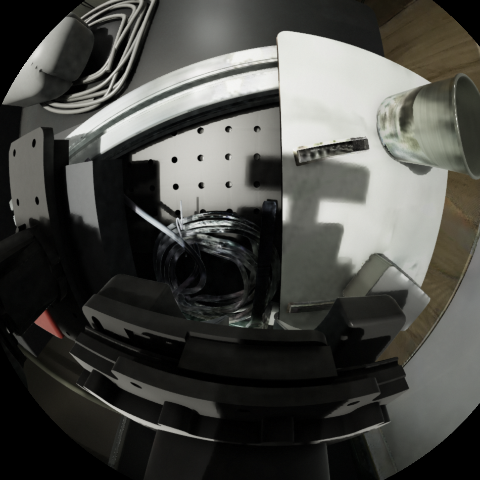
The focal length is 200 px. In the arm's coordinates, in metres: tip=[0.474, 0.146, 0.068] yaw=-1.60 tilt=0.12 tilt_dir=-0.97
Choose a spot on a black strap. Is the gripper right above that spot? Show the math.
Black strap: at (268, 224)
Going straight down, the gripper lands at: (249, 278)
Error right in the picture ≈ 0.012 m
Error up in the picture ≈ 0.068 m
Picture right, in the arm's axes = (cos(yaw), sin(yaw)) = (cos(-1.60), sin(-1.60)) = (-0.029, -1.000)
Picture up, in the arm's axes = (-sin(yaw), cos(yaw)) = (1.000, -0.029)
Move = error right × picture right + error up × picture up = 0.012 × (-0.029, -1.000) + 0.068 × (1.000, -0.029) = (0.068, -0.014) m
New position = tip + move = (0.474, 0.146) + (0.068, -0.014) = (0.542, 0.132) m
Length of the move = √(0.068² + (-0.014)²) = 0.069 m
Lined up (within 0.02 m)? 0.069 ≥ 0.02, so no
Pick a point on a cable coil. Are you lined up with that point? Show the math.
Cable coil: at (185, 235)
Going straight down, the gripper lands at: (249, 278)
Error right in the picture ≈ -0.059 m
Error up in the picture ≈ 0.057 m
Picture right, in the arm's axes = (cos(yaw), sin(yaw)) = (cos(-1.60), sin(-1.60)) = (-0.029, -1.000)
Picture up, in the arm's axes = (-sin(yaw), cos(yaw)) = (1.000, -0.029)
Move = error right × picture right + error up × picture up = -0.059 × (-0.029, -1.000) + 0.057 × (1.000, -0.029) = (0.059, 0.057) m
New position = tip + move = (0.474, 0.146) + (0.059, 0.057) = (0.533, 0.203) m
Length of the move = √(0.059² + 0.057²) = 0.082 m
Lined up (within 0.02 m)? 0.082 ≥ 0.02, so no
